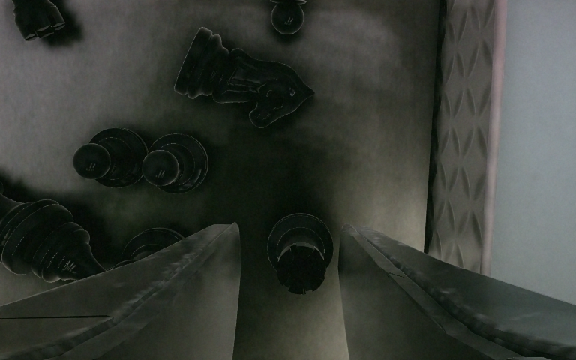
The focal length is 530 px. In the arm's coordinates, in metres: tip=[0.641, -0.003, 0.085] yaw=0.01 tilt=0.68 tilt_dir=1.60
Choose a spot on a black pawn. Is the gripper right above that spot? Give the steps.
Black pawn: at (169, 157)
Where the gripper would land: (291, 194)
Offset right in the image ≈ -0.028 m
Offset up in the image ≈ 0.010 m
Image right, in the arm's axes = (cos(yaw), sin(yaw)) = (cos(0.01), sin(0.01)) = (1.000, 0.010)
Image up, in the arm's axes = (-sin(yaw), cos(yaw)) = (-0.010, 1.000)
Move = offset right · image right + offset up · image up = -0.028 · (1.000, 0.010) + 0.010 · (-0.010, 1.000) = (-0.028, 0.010) m
Target = tip + move = (0.641, -0.003) + (-0.028, 0.010) = (0.613, 0.007) m
Length of the move = √((-0.028)² + 0.010²) = 0.030 m
Lined up (within 0.02 m)? 0.030 ≥ 0.02, so no
